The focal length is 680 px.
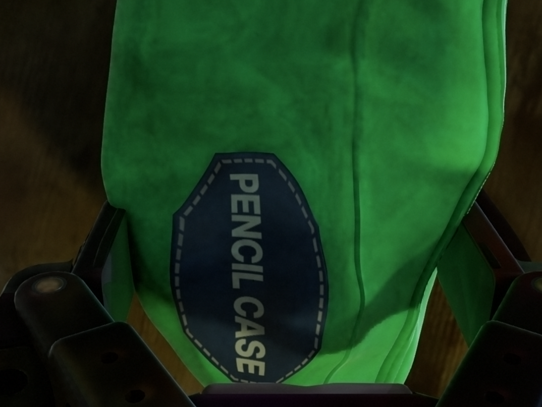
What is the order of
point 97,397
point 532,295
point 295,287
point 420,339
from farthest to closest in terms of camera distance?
point 420,339
point 295,287
point 532,295
point 97,397

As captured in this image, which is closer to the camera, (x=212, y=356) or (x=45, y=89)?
(x=212, y=356)

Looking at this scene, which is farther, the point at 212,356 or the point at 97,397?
the point at 212,356

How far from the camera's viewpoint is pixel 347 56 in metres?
0.131

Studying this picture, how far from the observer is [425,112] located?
137 millimetres

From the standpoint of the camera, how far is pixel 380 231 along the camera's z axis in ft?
0.449

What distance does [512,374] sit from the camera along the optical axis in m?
0.091

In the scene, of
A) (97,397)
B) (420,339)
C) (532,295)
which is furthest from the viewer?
(420,339)

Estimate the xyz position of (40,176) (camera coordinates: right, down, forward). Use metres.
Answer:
(-0.091, -0.011, 0.270)

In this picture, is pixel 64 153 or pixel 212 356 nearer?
pixel 212 356

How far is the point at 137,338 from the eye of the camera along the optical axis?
9.7 cm

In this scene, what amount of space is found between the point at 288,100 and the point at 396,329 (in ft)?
0.192

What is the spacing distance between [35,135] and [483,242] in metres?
0.193

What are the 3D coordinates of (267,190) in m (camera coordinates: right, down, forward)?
(-0.001, -0.003, 0.137)

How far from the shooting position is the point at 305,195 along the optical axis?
133 millimetres

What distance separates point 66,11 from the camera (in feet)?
0.877

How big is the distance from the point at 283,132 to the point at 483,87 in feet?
0.138

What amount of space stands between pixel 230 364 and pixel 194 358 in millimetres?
10

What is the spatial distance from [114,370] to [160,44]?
2.64 inches

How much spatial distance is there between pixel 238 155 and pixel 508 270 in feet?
0.185

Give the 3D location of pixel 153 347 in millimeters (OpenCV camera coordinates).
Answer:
(-46, 56, 269)

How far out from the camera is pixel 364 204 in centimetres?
13.4

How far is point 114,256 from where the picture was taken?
0.138m
